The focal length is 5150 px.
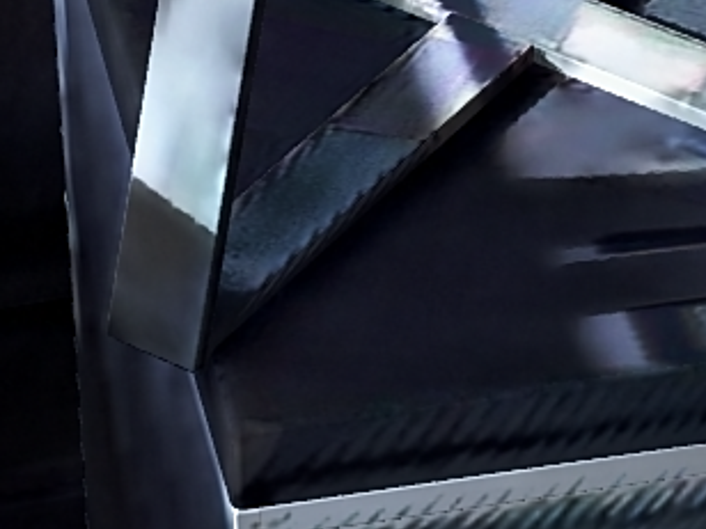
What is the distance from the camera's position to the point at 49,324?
3313mm

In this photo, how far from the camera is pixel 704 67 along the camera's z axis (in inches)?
98.31

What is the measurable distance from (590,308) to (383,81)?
7.47 inches

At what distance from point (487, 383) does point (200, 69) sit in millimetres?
193

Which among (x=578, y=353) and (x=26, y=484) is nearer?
(x=578, y=353)

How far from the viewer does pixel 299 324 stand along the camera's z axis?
236.2 centimetres

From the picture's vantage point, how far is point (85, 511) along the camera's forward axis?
3.170 metres

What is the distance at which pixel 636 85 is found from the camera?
248.7 centimetres

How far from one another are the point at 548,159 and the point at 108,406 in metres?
0.456

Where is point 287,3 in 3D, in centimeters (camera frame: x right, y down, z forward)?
(-3.2, -13.0, 256.1)

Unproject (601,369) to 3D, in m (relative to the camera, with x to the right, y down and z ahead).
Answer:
(0.113, 0.048, 2.333)

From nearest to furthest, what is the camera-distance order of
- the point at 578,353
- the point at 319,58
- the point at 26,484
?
the point at 578,353 < the point at 319,58 < the point at 26,484

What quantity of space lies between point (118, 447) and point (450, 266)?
0.464 metres

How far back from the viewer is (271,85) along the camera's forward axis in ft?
8.225

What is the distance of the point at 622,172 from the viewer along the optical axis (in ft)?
8.033

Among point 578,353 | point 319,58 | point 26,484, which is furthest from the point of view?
point 26,484

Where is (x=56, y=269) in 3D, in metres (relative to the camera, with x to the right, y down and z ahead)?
(-0.189, 0.003, 3.279)

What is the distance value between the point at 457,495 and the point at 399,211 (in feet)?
0.495

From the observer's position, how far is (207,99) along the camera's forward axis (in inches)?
90.43

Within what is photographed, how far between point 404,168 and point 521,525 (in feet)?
0.614

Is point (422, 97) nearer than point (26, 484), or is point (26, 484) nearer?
point (422, 97)

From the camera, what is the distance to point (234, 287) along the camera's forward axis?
2.368m
